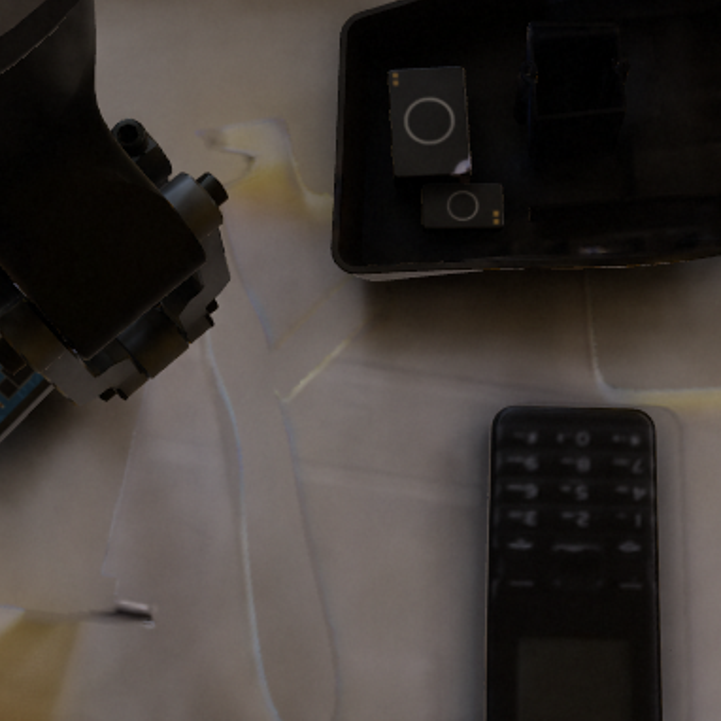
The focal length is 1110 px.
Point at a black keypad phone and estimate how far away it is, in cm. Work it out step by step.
Location: (555, 591)
Endpoints: (487, 563), (658, 563)
Apparent size = 658 − 487 = 171 px
Actual size ≈ 4.8 cm
Distance = focal length × actual size ÷ apparent size = 1110 × 4.8 ÷ 171 = 31.2 cm
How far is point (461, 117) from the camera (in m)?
0.34
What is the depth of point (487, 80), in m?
0.36
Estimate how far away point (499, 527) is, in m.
0.31
